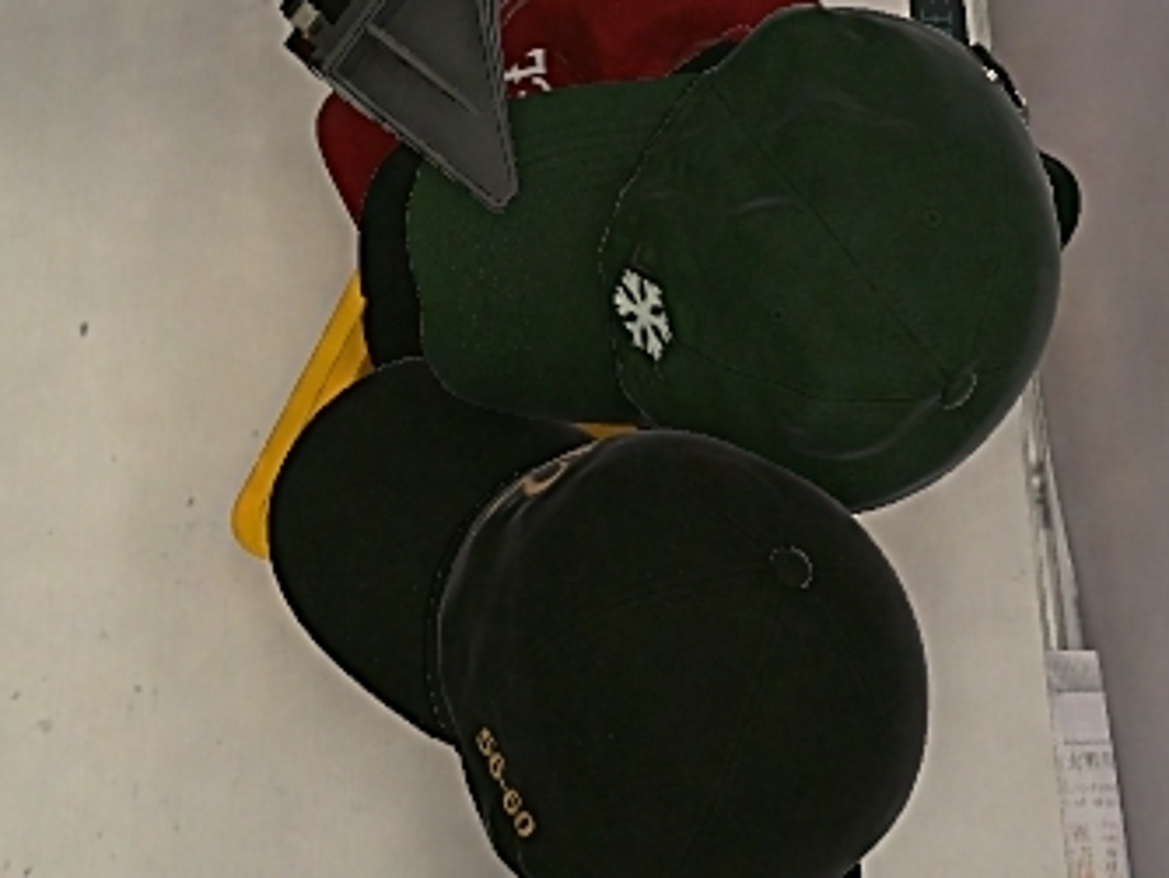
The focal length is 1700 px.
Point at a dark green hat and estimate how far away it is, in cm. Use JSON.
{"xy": [866, 299], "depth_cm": 55.6}
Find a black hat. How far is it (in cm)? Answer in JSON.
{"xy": [614, 659], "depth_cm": 55.3}
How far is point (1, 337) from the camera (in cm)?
85.0
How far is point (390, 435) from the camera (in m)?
0.674
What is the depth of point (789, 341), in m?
0.569
